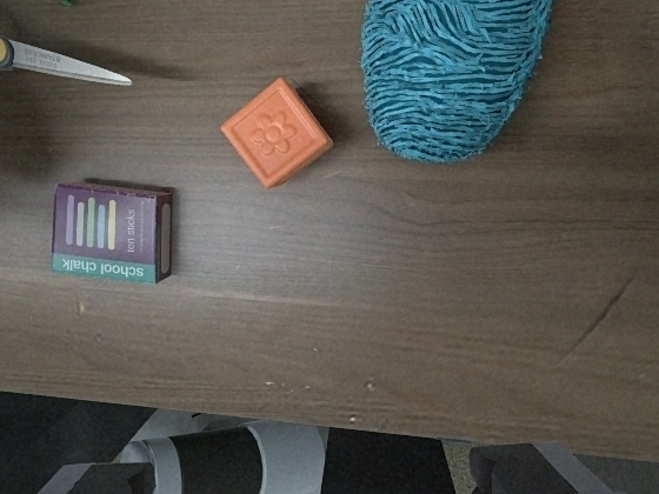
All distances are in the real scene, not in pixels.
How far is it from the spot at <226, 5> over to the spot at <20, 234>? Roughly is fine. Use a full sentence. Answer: The estimated distance from the spot at <20, 234> to the spot at <226, 5> is 26 cm.
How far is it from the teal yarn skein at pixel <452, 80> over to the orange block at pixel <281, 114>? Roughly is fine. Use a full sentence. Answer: The estimated distance from the orange block at pixel <281, 114> to the teal yarn skein at pixel <452, 80> is 11 cm.
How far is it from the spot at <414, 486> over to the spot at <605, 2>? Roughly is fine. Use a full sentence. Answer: The estimated distance from the spot at <605, 2> to the spot at <414, 486> is 47 cm.
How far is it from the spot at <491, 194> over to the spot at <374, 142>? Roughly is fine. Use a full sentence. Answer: The estimated distance from the spot at <374, 142> to the spot at <491, 194> is 10 cm.
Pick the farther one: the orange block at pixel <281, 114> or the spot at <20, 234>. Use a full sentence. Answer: Of the orange block at pixel <281, 114> and the spot at <20, 234>, the camera is farther from the spot at <20, 234>.
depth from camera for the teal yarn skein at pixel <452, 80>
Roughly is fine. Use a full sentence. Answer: The photo places the teal yarn skein at pixel <452, 80> at a depth of 28 cm.
